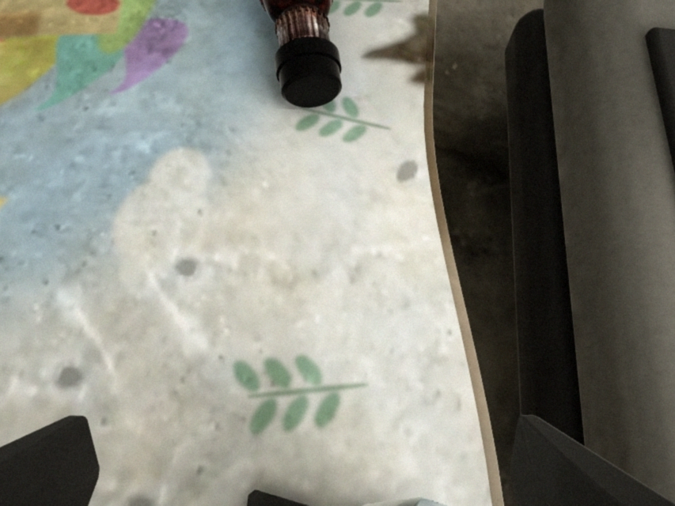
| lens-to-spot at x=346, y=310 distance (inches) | 7 |
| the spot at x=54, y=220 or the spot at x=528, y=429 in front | spot at x=528, y=429 |
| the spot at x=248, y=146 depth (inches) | 8 |
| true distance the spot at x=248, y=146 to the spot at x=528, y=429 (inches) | 7 |
